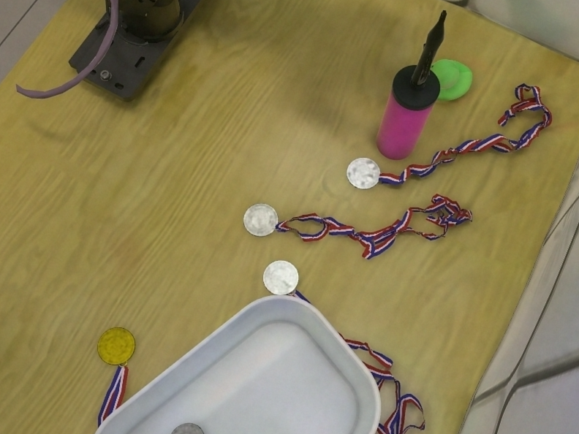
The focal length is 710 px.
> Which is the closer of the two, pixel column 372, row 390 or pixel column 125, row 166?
pixel column 372, row 390
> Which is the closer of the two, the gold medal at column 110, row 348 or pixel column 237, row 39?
the gold medal at column 110, row 348
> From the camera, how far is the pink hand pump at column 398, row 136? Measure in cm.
70.9 cm
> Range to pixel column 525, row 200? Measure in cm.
75.3 cm
